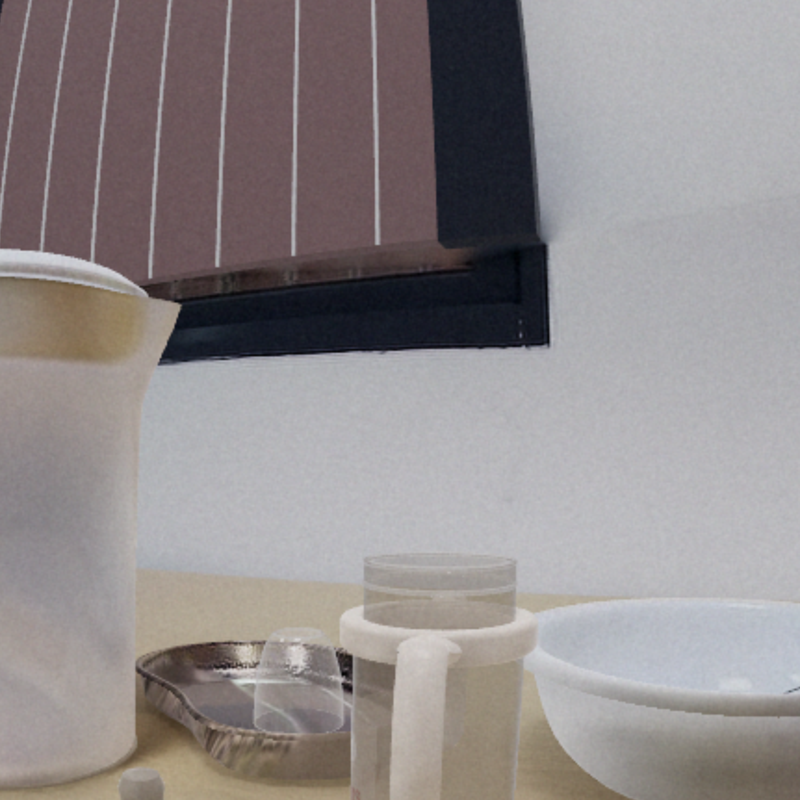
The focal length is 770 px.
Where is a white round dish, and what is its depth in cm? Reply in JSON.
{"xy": [659, 708], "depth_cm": 22.7}
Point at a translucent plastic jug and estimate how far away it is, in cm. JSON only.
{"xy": [10, 554], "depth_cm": 27.4}
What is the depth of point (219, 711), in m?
0.395
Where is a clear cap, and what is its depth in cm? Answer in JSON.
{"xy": [294, 680], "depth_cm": 36.0}
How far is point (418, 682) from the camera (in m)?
0.166
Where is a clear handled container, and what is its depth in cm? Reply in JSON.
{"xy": [429, 722], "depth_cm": 16.4}
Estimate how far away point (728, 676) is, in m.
0.363
